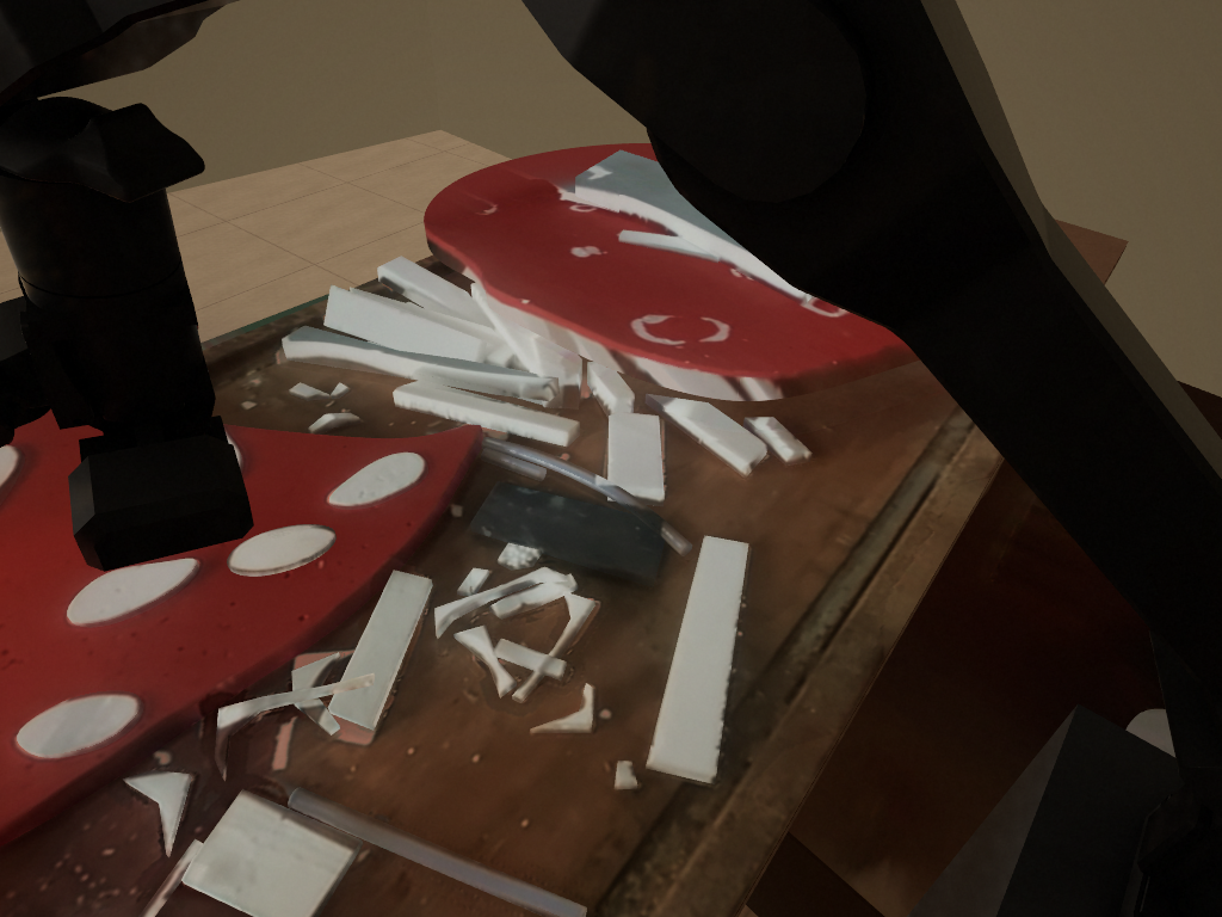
Could a parallel gripper set to 10mm close around the short white bar seen at [393, 615]?
A) Yes
B) No
Answer: B
Tell me the distance between the short white bar seen at [393, 615] and the red mushroom cap seen at [581, 278].
A) 279mm
B) 65mm
C) 172mm
D) 106mm
Answer: A
Is the long white bar seen at [690, 755] more than 40mm wide, edge to edge?
A) No
B) Yes
Answer: A
What depth would a depth sensor at the camera report for the long white bar seen at [690, 755]?
A) 592mm
B) 335mm
Answer: B
Measure the dark rectangular slab seen at [598, 540] for me, longest side.
A) 113mm
B) 68mm
C) 187mm
D) 309mm
Answer: A
